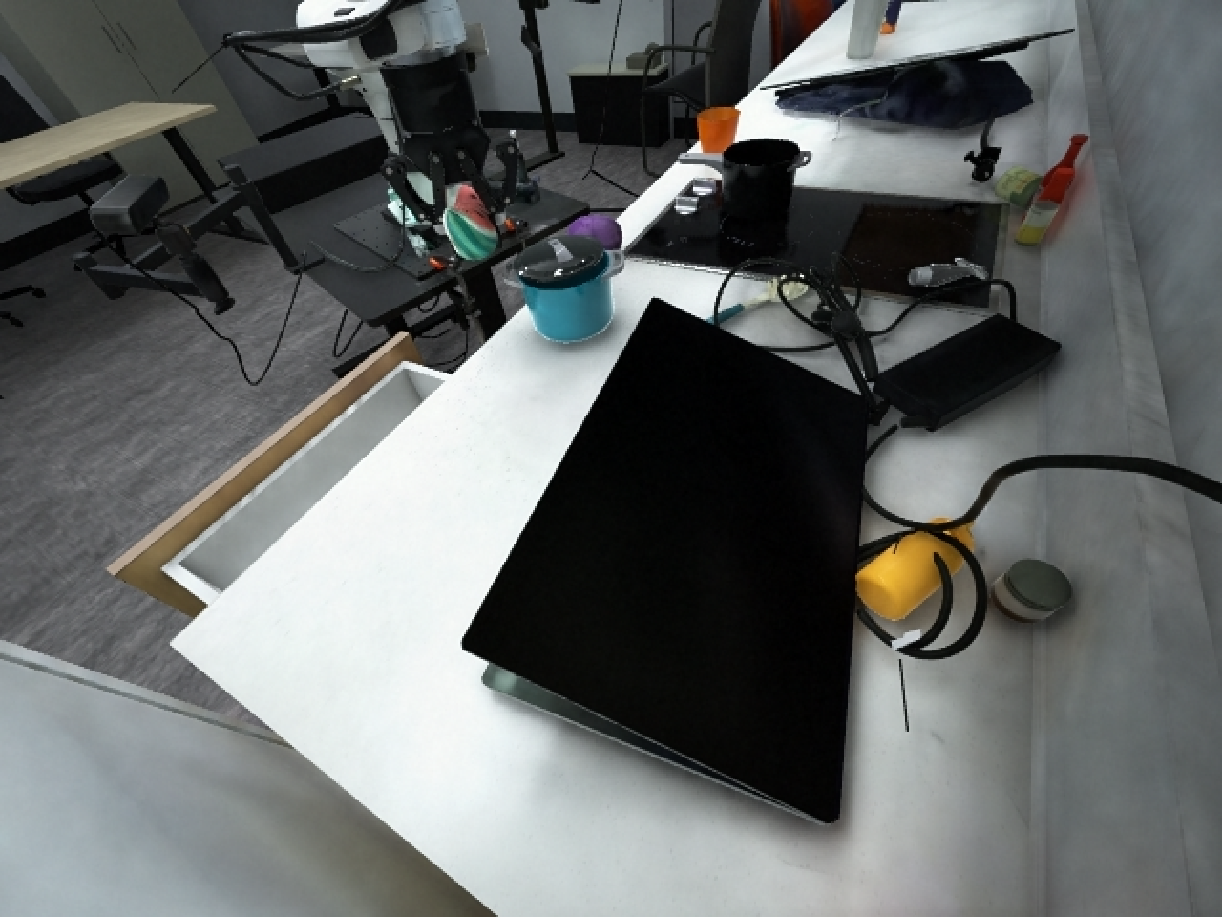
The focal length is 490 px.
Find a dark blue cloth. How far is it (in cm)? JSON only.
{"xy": [923, 88], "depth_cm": 89.1}
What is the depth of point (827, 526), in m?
0.381
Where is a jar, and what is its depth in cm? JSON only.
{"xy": [1033, 595], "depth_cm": 32.6}
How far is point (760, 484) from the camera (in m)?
0.386
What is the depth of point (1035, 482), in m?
0.419
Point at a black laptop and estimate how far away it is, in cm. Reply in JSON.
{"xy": [701, 572], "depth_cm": 33.3}
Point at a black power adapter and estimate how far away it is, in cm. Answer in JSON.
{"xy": [951, 392], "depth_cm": 46.2}
